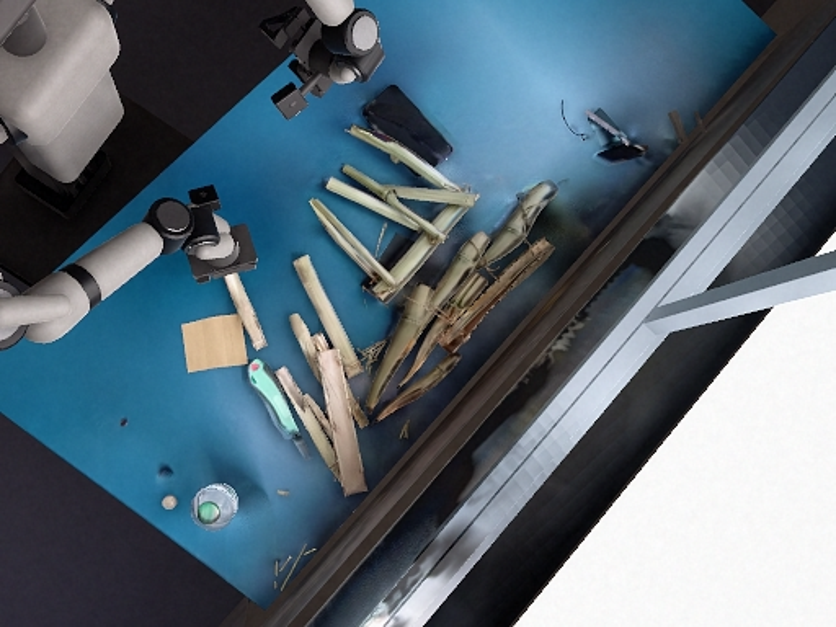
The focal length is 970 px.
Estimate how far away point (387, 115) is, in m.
1.72
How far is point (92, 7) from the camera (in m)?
1.27
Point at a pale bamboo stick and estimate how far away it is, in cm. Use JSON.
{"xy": [237, 286], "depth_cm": 162.2}
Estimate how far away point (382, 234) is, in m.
1.70
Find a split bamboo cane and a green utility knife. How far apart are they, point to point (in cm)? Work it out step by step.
Split bamboo cane: at (306, 413), depth ≈ 161.1 cm
Green utility knife: at (258, 382), depth ≈ 161.1 cm
Difference across the image ≈ 9.4 cm
Depth difference = 161.1 - 161.1 = 0.0 cm
Total distance = √(difference across the image² + depth difference²) = √(9.4² + 0.0²) = 9.4 cm
